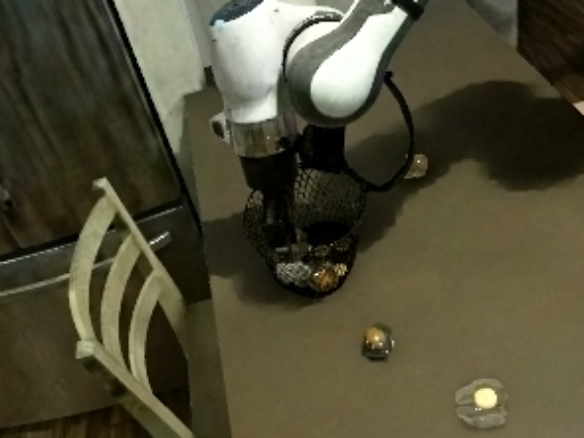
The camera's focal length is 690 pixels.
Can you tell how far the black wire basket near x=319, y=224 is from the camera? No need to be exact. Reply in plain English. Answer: Around 109 cm.
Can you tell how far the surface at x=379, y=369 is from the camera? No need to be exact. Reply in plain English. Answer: Around 85 cm.
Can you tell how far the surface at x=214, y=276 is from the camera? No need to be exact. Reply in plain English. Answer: Around 105 cm.
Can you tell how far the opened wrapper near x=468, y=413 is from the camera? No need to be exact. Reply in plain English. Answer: Around 77 cm.
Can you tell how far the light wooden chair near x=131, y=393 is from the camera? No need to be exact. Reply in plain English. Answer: Around 100 cm.
